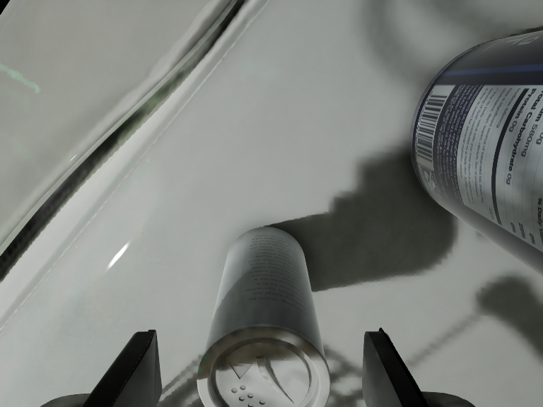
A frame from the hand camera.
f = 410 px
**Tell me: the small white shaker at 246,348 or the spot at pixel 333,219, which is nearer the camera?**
The small white shaker at 246,348 is closer to the camera.

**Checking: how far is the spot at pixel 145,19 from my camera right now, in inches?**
8.1 inches from the camera.

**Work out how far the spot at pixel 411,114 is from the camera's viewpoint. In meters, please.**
It's about 0.191 meters away.

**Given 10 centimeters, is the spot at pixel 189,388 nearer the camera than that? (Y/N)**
N.

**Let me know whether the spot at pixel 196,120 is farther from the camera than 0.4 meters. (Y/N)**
N.

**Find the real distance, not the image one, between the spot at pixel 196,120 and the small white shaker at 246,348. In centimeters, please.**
Roughly 11.3 centimeters in a straight line.

